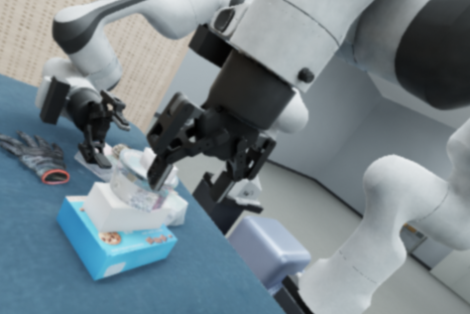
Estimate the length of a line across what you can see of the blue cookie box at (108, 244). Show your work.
Actual span: about 17.4 cm
Opposite edges: (61, 227), (156, 261)
Span in pixels = sqrt((156 - 61)^2 + (261 - 227)^2) = 101 px
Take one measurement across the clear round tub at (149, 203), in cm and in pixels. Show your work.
Actual span: about 9.6 cm
Opposite edges: (112, 176), (164, 204)
Span in pixels = sqrt((164 - 112)^2 + (204 - 176)^2) = 59 px
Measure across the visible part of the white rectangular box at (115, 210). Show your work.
Actual span: about 14.2 cm
Opposite edges: (84, 201), (161, 225)
Span in pixels = sqrt((161 - 84)^2 + (225 - 201)^2) = 81 px
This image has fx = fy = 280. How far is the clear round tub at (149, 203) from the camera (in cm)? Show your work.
Distance from the camera = focal length * actual span / span in pixels = 280 * 9.6 / 59 = 45.6 cm
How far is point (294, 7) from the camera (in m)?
0.22
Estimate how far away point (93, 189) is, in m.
0.46
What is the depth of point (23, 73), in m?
1.26
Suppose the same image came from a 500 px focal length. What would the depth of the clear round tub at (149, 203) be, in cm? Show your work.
Distance from the camera = focal length * actual span / span in pixels = 500 * 9.6 / 59 = 81.4 cm
